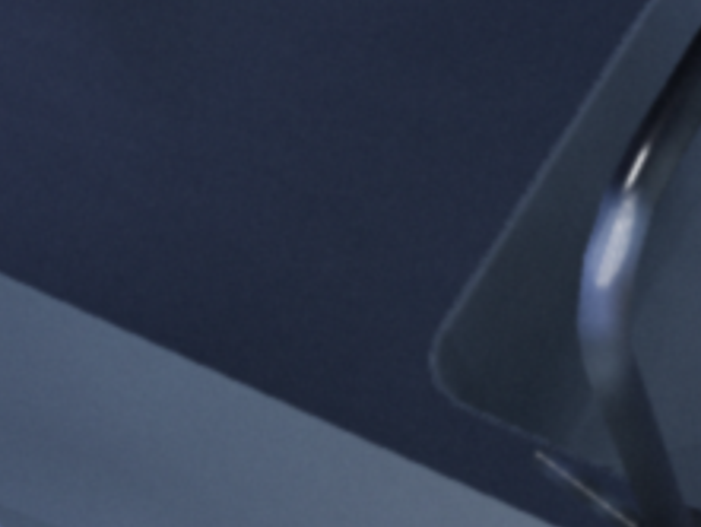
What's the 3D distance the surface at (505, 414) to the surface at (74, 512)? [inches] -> 14.4 inches
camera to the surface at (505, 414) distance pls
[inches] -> 44.1 inches
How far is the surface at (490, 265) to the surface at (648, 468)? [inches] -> 11.6 inches
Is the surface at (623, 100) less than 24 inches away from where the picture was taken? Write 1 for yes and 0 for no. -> 0
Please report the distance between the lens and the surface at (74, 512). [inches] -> 32.6 inches
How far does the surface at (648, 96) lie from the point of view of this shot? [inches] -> 45.0 inches
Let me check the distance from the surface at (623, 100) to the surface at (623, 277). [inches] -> 18.1 inches
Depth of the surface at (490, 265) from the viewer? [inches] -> 41.2 inches
